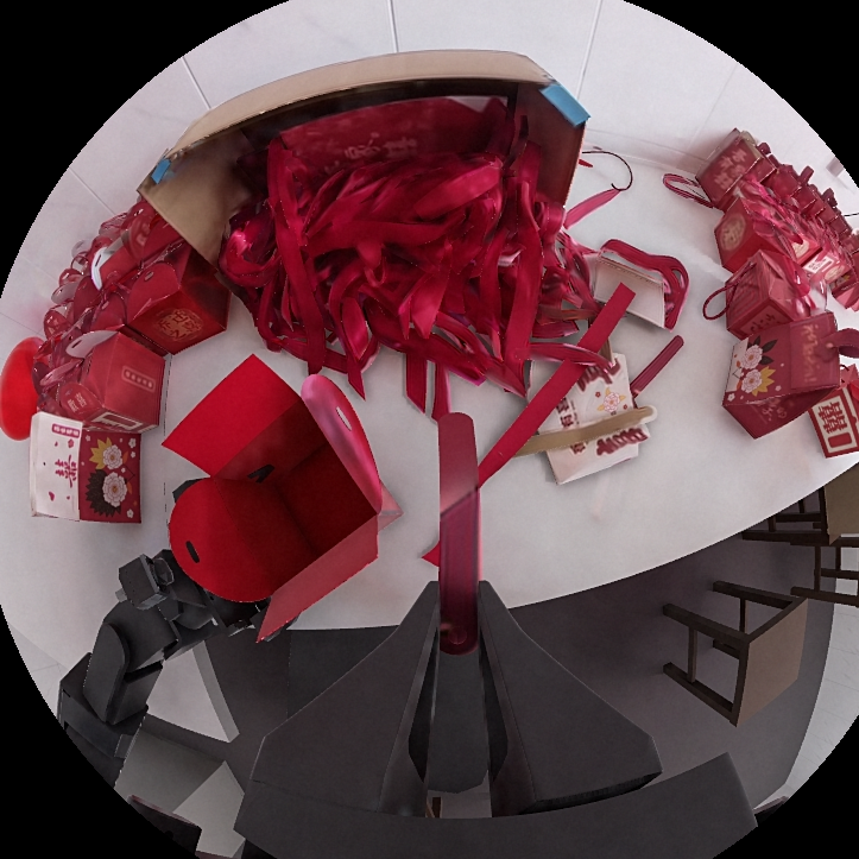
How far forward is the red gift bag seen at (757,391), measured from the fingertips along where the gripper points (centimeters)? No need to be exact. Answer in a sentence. For the fingertips to be even with the red gift bag seen at (757,391), the arm must advance 17 centimeters.
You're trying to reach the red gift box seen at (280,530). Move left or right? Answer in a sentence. With the gripper as reference, the red gift box seen at (280,530) sits to the left.
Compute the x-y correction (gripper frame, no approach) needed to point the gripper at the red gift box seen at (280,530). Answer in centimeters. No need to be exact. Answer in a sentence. The sideways and vertical offset from the gripper's axis to the red gift box seen at (280,530) is 14 centimeters to the left and 7 centimeters down.
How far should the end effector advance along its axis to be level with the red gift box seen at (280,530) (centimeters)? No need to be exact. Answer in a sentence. The remaining forward travel before the fingers are even with the red gift box seen at (280,530) is 12 centimeters.
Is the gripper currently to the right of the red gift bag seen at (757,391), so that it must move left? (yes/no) no
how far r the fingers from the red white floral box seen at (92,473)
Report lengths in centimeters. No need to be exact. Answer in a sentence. From the end effector fingertips to the red white floral box seen at (92,473) it is 42 centimeters.
